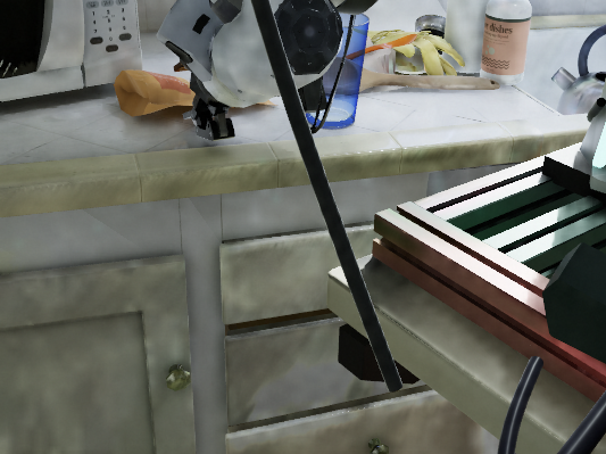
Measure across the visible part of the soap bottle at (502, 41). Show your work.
True size: about 6.5 cm
Opposite edges: (483, 39), (527, 44)
Apparent size = sqrt((527 - 483)^2 + (44 - 39)^2) = 44 px
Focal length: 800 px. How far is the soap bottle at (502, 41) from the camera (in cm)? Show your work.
Distance = focal length * true size / apparent size = 800 * 6.5 / 44 = 118.2 cm
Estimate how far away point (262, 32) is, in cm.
26.2
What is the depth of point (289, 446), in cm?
112.8
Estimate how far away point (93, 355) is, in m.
0.967
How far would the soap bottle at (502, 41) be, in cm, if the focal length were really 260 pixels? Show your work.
Distance = focal length * true size / apparent size = 260 * 6.5 / 44 = 38.4 cm
